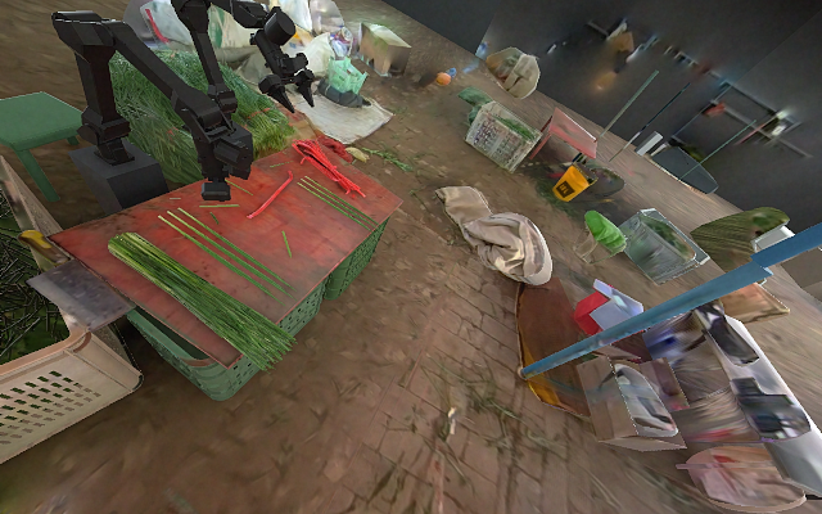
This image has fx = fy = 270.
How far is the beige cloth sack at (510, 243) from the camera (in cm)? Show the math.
True size ≈ 85.7 cm
Edges: (443, 207), (552, 266)
Size in pixels = sqrt((552 - 443)^2 + (266 - 207)^2) = 124 px
Distance from the camera = focal length * true size / size in pixels = 270 * 85.7 / 124 = 186.6 cm
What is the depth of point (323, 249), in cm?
89.4
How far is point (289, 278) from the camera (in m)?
0.79
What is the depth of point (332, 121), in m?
2.08
